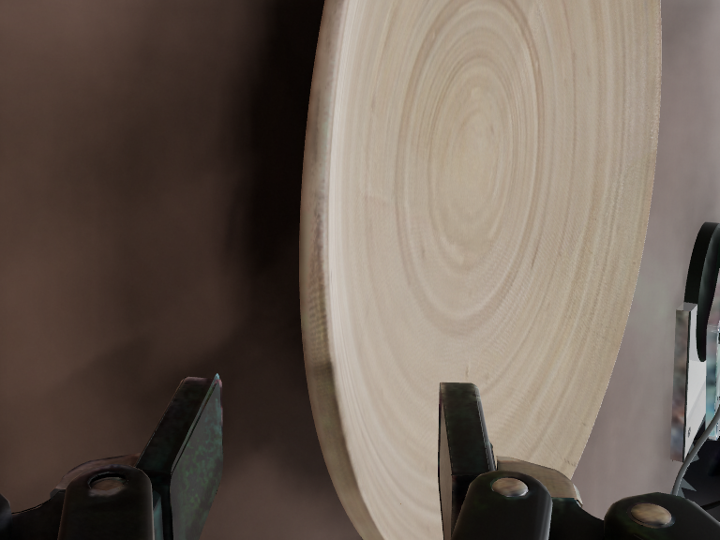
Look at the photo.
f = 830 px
What's the range from the camera to the spot at pixel (x=491, y=367)? In cm, please. Round it.

34 cm

What's the range from the camera to the spot at pixel (x=379, y=527)? In cm, please. Round it.

22 cm

What's the range from the camera to the spot at pixel (x=190, y=413)? In cm, please. Round it.

14 cm

What's the range from the camera to the spot at pixel (x=61, y=483)? In cm, please. Round it.

13 cm

What's the range from the camera to the spot at pixel (x=573, y=527)? In cm, please. Round it.

12 cm

What's the range from the camera to the spot at pixel (x=591, y=319)? In cm, please. Round it.

41 cm

How far back from the lens is the spot at pixel (x=163, y=437)? In cm, please. Round it.

14 cm

Please give distance of the spot at pixel (x=573, y=527) from the spot at pixel (x=379, y=527). In cm, please. Round it.

11 cm

